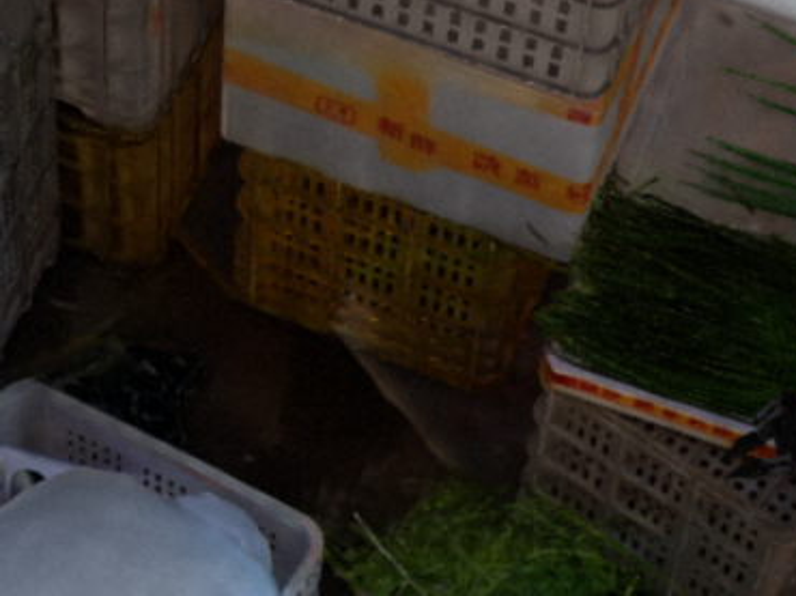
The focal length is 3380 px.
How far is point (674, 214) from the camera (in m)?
3.839
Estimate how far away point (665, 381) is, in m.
3.744
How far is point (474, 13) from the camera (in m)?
3.496
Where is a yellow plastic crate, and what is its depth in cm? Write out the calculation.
Pixel: (495, 345)
Edge pixels: (239, 224), (524, 331)
Size in pixels = sqrt((524 - 239)^2 + (331 - 224)^2) = 304 px
Actual size: about 37.3 cm
Depth = focal length * actual size / size in pixels = 3380 * 37.3 / 304 = 414.7 cm
